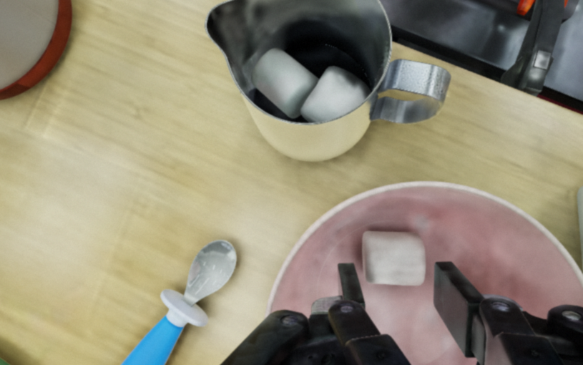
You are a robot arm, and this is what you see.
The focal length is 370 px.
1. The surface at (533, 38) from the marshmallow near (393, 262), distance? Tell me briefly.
roughly 18.2 centimeters
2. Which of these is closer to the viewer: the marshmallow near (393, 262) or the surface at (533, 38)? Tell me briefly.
The marshmallow near (393, 262), it seems.
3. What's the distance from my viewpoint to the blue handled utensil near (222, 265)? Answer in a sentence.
The camera is 23.3 centimeters from the blue handled utensil near (222, 265).
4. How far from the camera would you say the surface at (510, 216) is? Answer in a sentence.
The depth is 14.6 centimeters.
